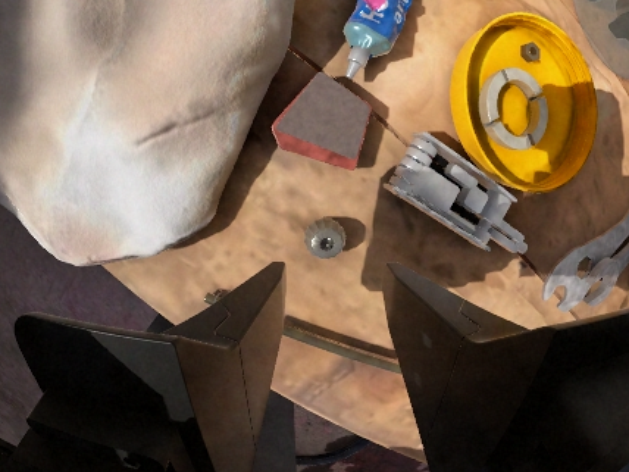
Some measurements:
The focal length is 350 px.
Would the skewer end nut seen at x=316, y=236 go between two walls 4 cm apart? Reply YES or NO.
YES
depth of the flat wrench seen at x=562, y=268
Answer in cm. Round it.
~17 cm
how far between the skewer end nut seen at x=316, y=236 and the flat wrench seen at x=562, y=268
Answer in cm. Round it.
~15 cm
